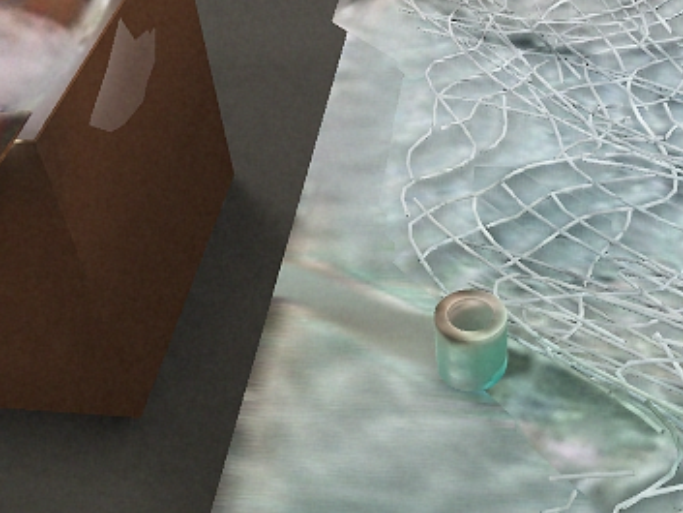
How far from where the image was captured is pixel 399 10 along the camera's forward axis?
3.708 ft

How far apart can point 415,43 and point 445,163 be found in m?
0.208

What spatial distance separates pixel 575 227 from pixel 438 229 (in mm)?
115

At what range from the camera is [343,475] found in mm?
703

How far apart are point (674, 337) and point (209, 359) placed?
1.175 metres

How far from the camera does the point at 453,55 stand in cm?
104.5

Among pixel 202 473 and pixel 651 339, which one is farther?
pixel 202 473

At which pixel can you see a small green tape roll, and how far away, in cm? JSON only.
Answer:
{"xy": [475, 335], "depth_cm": 71.0}

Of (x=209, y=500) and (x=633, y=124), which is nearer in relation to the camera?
(x=633, y=124)

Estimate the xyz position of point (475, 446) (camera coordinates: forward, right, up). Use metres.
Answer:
(0.710, 0.093, -0.132)

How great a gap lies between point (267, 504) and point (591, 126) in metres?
0.469

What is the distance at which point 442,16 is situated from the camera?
3.615ft

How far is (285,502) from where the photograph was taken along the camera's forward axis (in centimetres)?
69.2

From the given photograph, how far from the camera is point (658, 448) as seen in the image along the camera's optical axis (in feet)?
2.152

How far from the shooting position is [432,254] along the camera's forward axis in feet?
2.800

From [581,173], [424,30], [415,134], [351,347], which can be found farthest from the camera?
[424,30]

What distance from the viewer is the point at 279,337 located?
806 millimetres

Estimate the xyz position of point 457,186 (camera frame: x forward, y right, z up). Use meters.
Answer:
(0.919, 0.105, 0.063)
